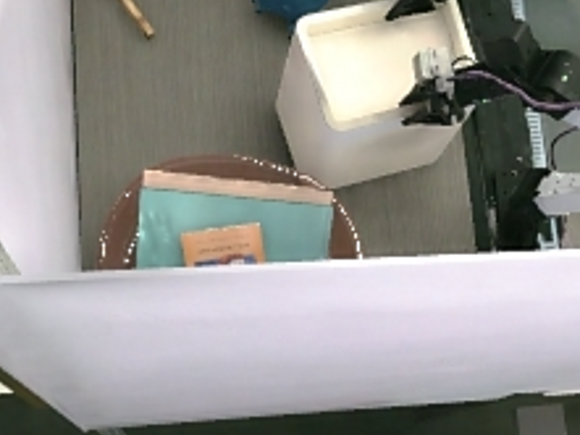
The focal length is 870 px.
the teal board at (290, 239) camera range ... 144 cm.
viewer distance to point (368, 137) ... 141 cm.
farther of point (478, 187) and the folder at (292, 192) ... Point (478, 187).
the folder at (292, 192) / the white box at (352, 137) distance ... 14 cm.
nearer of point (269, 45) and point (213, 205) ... Point (213, 205).
